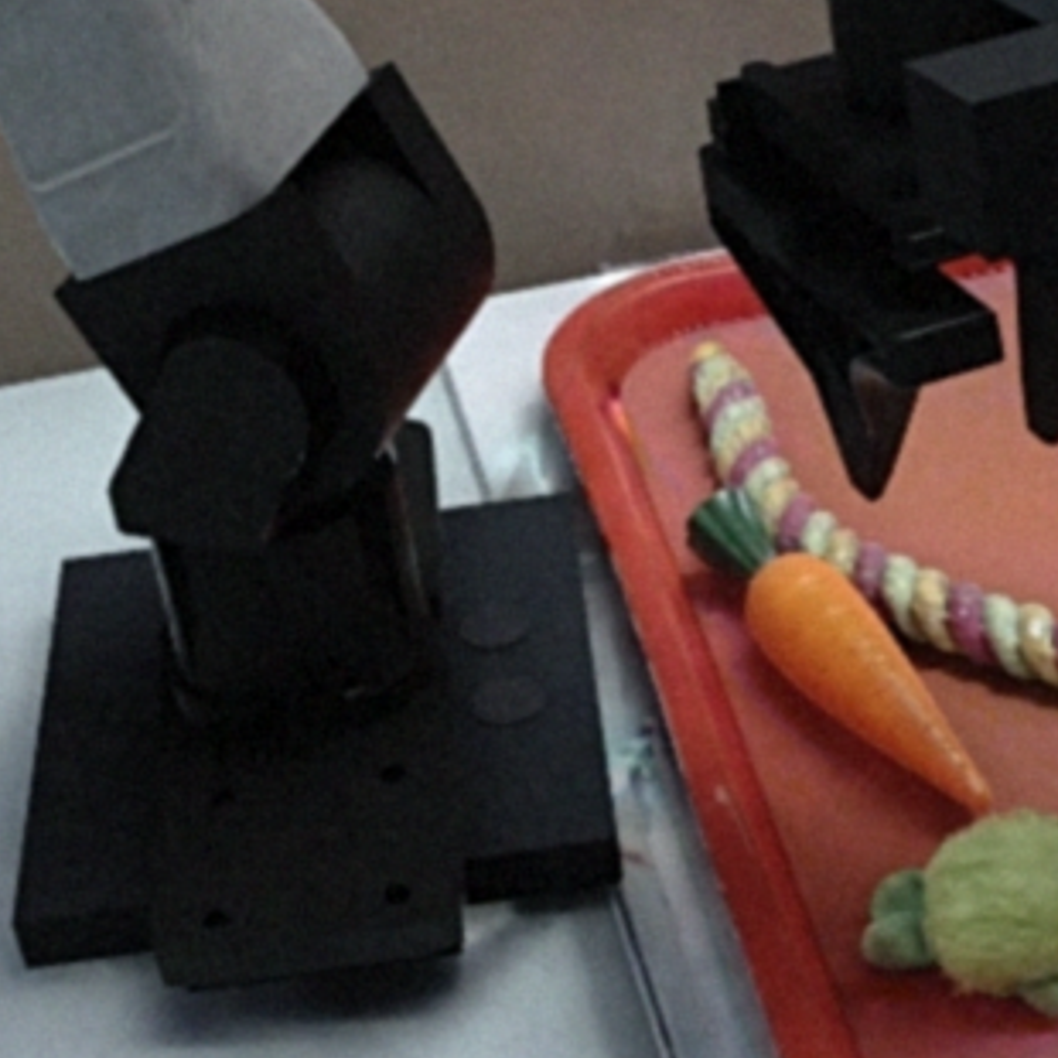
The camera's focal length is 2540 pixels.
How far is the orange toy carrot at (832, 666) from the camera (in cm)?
62.3
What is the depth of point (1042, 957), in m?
0.533
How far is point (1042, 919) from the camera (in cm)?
53.1
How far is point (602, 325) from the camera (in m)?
0.765
